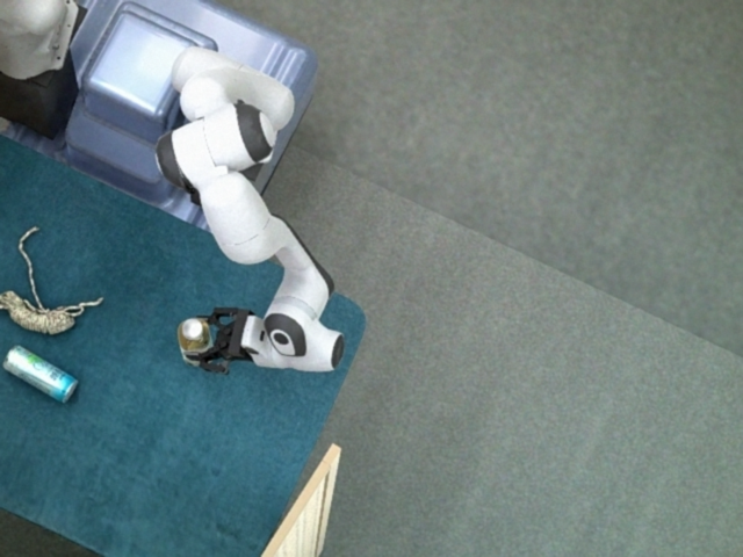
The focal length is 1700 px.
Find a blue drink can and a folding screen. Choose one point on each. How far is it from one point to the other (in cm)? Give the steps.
Blue drink can: at (49, 376), depth ≈ 350.8 cm
Folding screen: at (298, 542), depth ≈ 314.0 cm
Gap across the image ≈ 60.3 cm
Depth gap = 350.8 - 314.0 = 36.8 cm
Total distance = √(gap across the image² + depth gap²) = √(60.3² + 36.8²) = 70.6 cm
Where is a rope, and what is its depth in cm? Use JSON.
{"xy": [53, 327], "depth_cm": 355.4}
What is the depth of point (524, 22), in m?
4.679
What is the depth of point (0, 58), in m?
3.666
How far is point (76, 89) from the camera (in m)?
4.053
